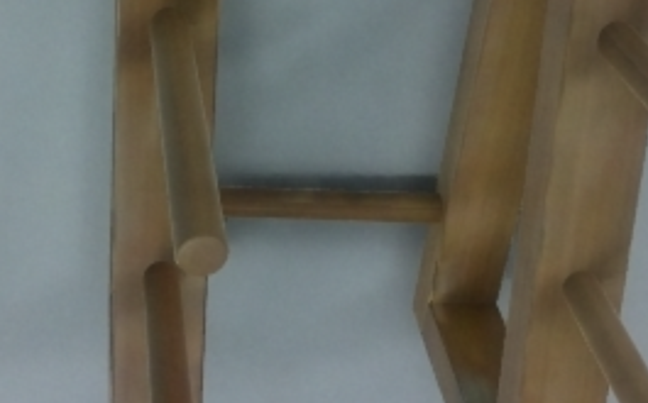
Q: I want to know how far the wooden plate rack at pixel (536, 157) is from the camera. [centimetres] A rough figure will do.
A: 27 cm
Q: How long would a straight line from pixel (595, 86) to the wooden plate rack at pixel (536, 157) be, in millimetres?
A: 22 mm
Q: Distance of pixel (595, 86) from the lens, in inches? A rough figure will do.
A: 10 in
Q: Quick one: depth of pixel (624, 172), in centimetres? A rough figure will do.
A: 27 cm
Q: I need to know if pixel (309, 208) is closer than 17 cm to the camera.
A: No
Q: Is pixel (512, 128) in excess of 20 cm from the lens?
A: Yes
